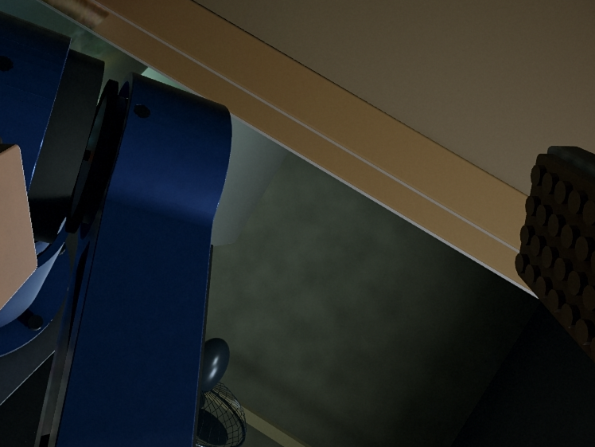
Is the gap between the camera and the surface at column 240, row 12 smaller than 2400 millimetres?
A) No B) Yes
B
Is the gap between the camera and the surface at column 2, row 333 smaller than 530 millimetres?
A) No B) Yes
B
Is the gap between the camera and the surface at column 122, row 323 smaller than 420 millimetres?
A) No B) Yes
B
Is the gap between the camera and the surface at column 294, row 149 smaller than 2000 millimetres?
A) Yes B) No
A
Is the gap between the camera and the surface at column 390, row 103 smaller than 400 millimetres?
A) Yes B) No
B
Is the gap between the camera and the surface at column 36, row 421 smaller than 300 millimetres?
A) No B) Yes
A
